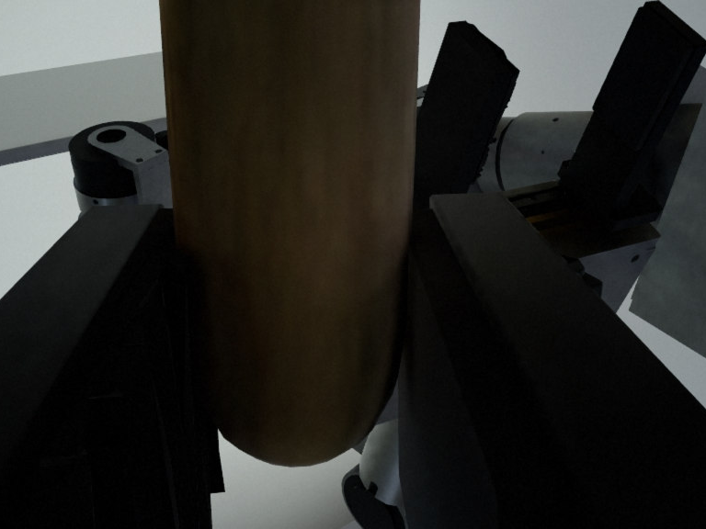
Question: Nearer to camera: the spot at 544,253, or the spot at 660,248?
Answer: the spot at 544,253

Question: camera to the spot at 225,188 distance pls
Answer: ~6.2 cm

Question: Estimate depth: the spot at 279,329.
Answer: ~6.5 cm

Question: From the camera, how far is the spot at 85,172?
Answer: ~61.0 cm

